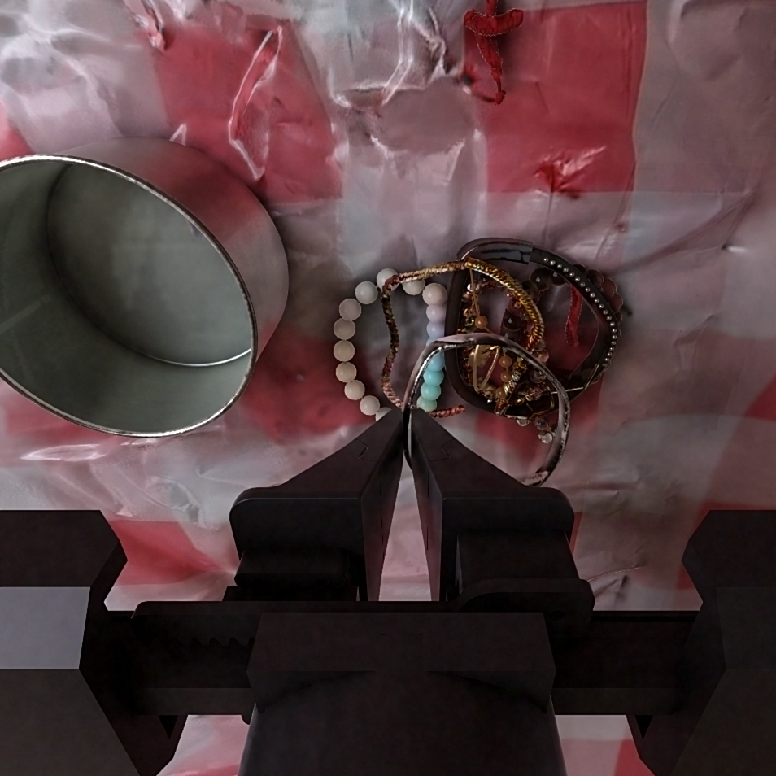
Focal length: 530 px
| fingertips to the brown bead bracelet at (x=544, y=278) | 3.0 in |
| the bracelet at (x=544, y=436) L-R distance from jaws | right: 2.4 in |
| TCP to the black studded bracelet at (x=607, y=330) along tool axis | 1.4 in |
| sideways alignment to the open metal tin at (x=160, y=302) | left: 4.2 in |
| the open metal tin ahead of fingertips along the approach axis | 2.2 in |
